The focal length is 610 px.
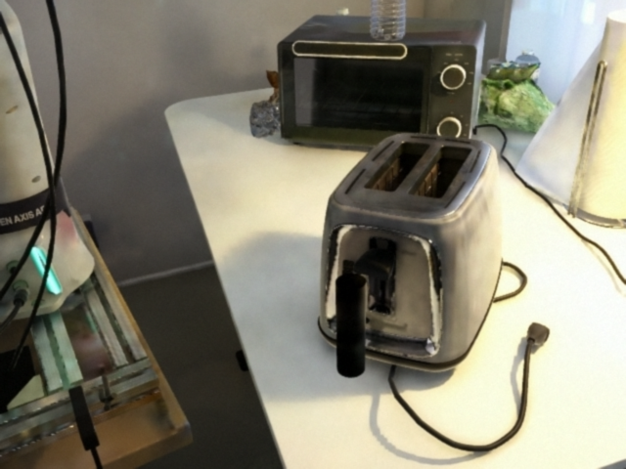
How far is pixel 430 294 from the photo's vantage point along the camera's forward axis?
1.968 ft

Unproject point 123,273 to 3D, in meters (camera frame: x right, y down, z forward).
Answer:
(-0.653, 0.133, 2.093)

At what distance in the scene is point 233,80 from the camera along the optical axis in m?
1.904

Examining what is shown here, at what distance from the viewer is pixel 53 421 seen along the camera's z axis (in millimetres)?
643

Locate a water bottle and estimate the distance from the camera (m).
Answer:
[381, 27], 1.046 m

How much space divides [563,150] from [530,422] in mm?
515

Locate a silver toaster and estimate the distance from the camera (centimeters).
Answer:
(389, 223), 58.1 centimeters

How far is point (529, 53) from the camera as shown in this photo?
1307 millimetres

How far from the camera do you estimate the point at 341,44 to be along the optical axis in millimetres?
1049

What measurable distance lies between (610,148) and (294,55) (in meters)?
0.565

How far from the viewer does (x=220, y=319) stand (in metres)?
1.928

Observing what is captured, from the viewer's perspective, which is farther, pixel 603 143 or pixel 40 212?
pixel 603 143

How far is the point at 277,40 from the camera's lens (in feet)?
6.209

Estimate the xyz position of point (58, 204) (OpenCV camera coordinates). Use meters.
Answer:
(-0.320, -0.037, 0.761)

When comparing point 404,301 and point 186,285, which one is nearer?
point 404,301

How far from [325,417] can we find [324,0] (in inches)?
61.71

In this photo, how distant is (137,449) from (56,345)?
0.193 metres

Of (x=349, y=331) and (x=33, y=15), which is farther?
(x=33, y=15)

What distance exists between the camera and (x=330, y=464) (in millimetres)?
562
